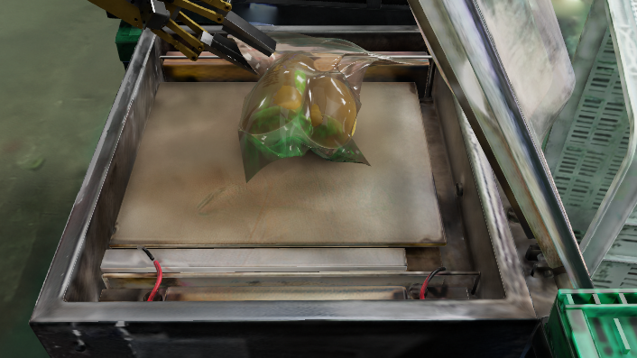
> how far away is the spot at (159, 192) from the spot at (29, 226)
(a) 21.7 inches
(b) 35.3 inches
b
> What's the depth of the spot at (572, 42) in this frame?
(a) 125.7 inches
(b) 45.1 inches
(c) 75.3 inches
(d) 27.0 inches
c
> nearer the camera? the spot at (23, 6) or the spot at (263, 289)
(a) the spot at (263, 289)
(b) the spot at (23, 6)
a
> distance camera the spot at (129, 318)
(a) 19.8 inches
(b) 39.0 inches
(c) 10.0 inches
a
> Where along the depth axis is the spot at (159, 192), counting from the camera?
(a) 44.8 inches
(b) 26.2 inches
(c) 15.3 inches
b
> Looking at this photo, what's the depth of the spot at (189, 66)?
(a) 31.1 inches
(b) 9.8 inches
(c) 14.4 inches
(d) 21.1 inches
a
